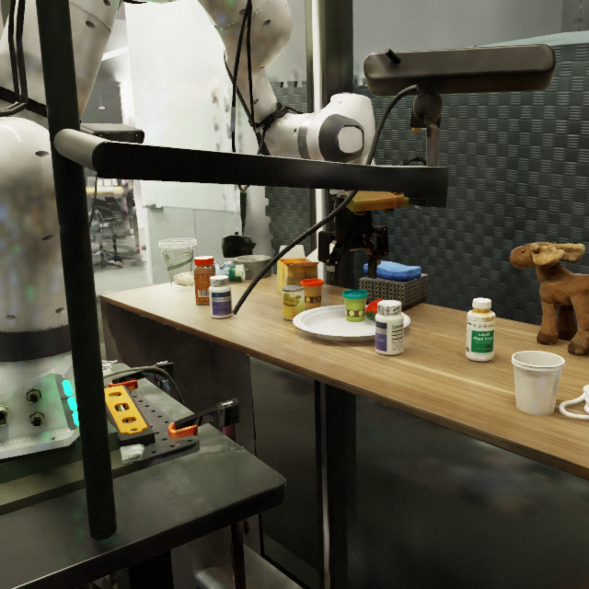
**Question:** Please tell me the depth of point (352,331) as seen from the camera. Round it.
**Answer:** Looks like 111 centimeters.

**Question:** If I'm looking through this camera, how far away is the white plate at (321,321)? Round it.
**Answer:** Roughly 118 centimeters.

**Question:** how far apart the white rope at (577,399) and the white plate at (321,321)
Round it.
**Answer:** Around 52 centimeters.

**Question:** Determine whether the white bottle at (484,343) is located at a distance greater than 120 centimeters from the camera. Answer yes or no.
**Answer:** no

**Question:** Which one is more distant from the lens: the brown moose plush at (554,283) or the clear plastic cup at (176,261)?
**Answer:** It's the clear plastic cup.

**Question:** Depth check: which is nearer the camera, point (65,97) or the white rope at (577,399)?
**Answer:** Point (65,97) sits closer.

